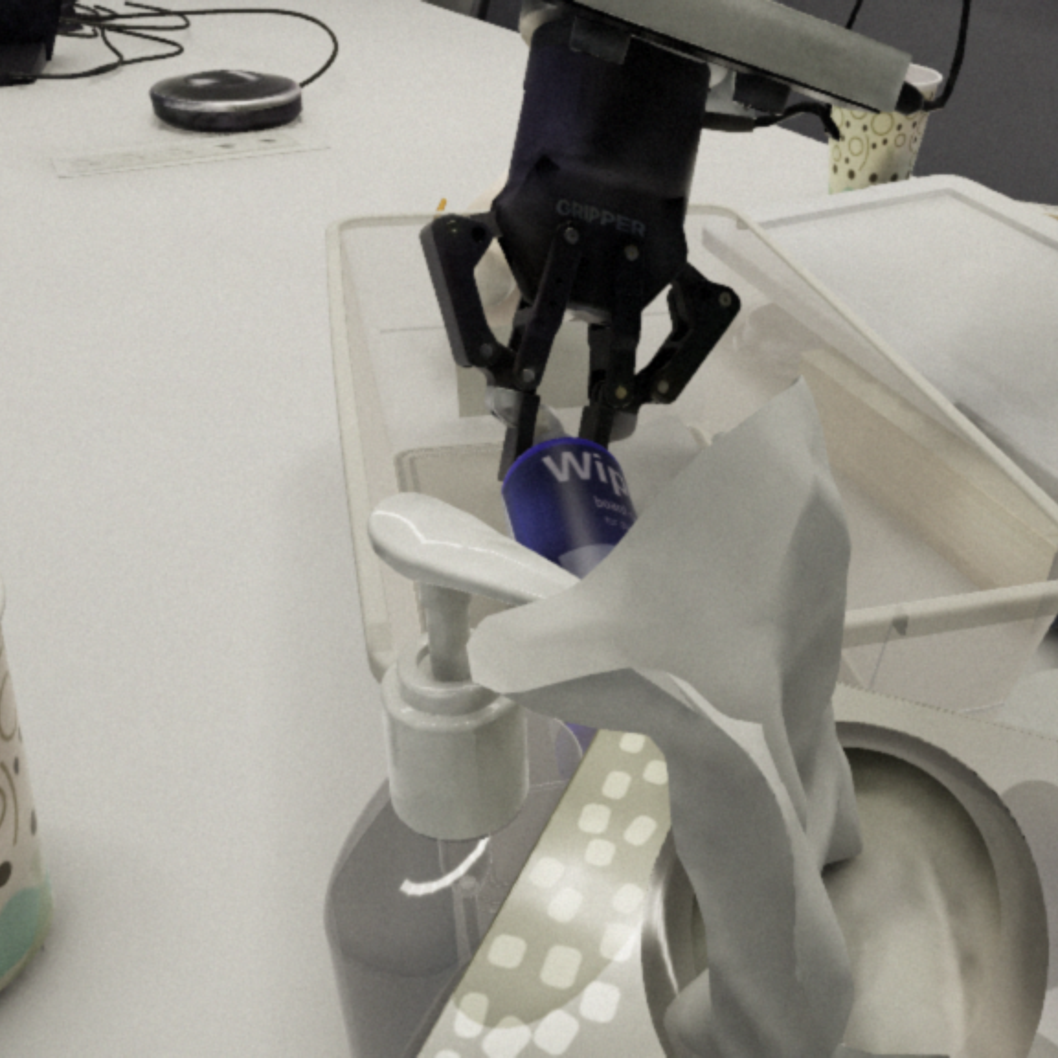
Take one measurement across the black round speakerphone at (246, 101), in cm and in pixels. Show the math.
True size ≈ 13.3 cm
Edges: (151, 101), (301, 101)
Size in pixels = 301 - 151 = 150 px
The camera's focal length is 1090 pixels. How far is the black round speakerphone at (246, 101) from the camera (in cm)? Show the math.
Depth = focal length * true size / size in pixels = 1090 * 13.3 / 150 = 96.6 cm
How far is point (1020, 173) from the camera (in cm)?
204.1
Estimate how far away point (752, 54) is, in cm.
37.1
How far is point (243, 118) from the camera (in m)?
1.007
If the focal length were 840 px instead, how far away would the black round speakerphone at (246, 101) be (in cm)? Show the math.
Depth = focal length * true size / size in pixels = 840 * 13.3 / 150 = 74.5 cm
